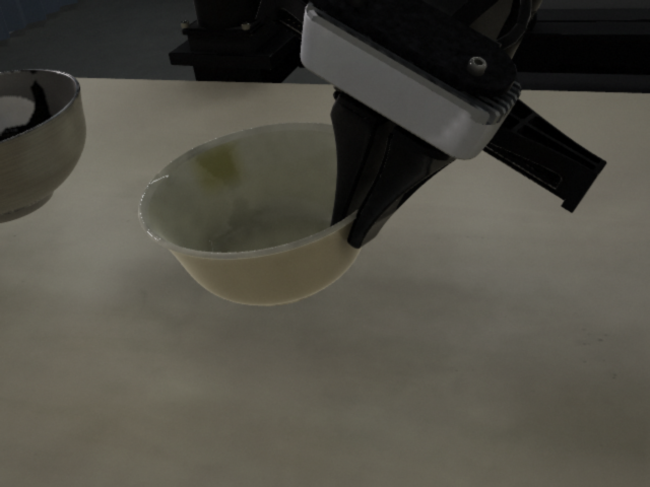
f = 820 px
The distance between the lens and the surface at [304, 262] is 38.2 cm.
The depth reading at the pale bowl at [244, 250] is 45.7 cm.
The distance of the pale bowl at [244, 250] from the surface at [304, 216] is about 4.1 cm.
